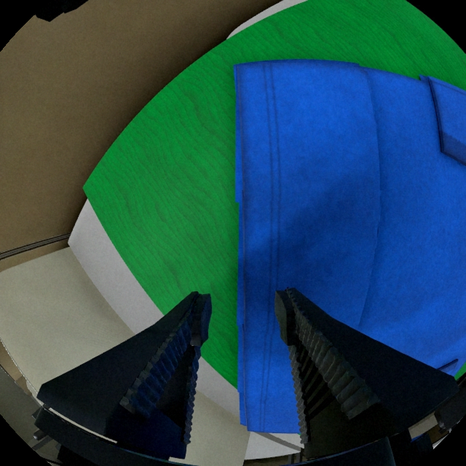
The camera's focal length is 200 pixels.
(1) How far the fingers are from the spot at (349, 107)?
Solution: 11.4 centimeters.
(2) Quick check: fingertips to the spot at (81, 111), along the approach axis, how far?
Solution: 13.3 centimeters.
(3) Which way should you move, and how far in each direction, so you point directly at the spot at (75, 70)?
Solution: Left: 16.3 centimeters and up: 16.9 centimeters.
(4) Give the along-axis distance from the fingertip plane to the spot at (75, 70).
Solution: 9.5 centimeters.
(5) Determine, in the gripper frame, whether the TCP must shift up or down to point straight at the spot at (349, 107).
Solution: Up.
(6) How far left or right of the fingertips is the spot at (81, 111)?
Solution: Left: 18.5 centimeters.
